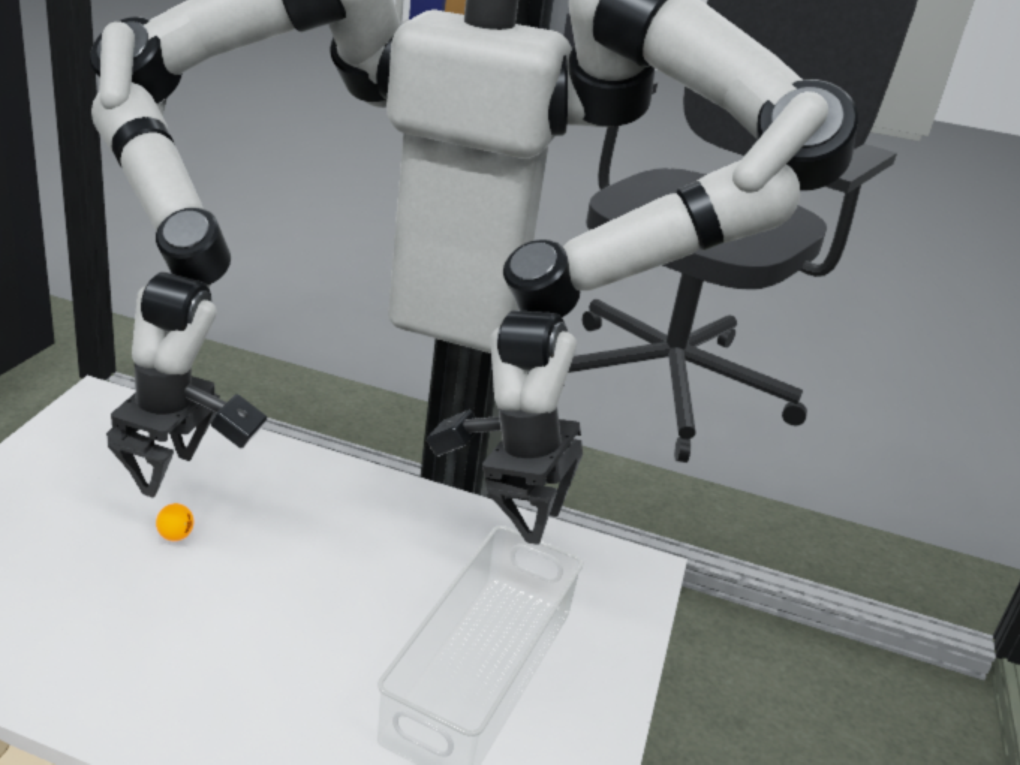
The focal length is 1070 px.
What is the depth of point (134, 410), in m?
1.079
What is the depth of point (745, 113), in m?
1.026
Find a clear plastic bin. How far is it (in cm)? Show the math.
Pixel: (489, 645)
Endpoints: (423, 618), (530, 680)
Apparent span = √((530 - 423)² + (680 - 618)²) = 124 px
Real span ≈ 11.9 cm
Distance = focal length · real span / apparent span = 1070 · 11.9 / 124 = 102.7 cm
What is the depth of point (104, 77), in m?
1.157
